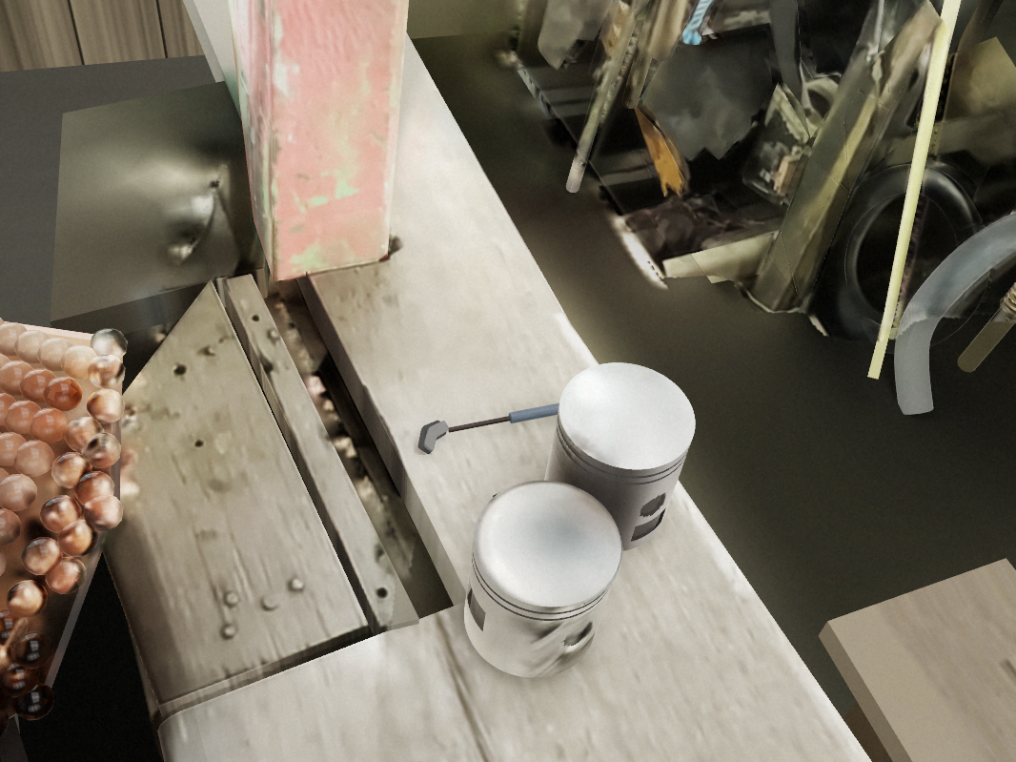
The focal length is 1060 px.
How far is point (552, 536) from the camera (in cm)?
47.5
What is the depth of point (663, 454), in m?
0.52
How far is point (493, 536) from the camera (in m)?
0.47
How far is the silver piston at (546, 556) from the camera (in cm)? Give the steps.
Real size ≈ 9.5 cm
Opposite edges: (531, 677), (556, 481)
Size in the image = sqrt((556 - 531)^2 + (677 - 481)^2) = 198 px
Distance from the camera = focal length * real size / size in the image = 1060 * 9.5 / 198 = 50.9 cm
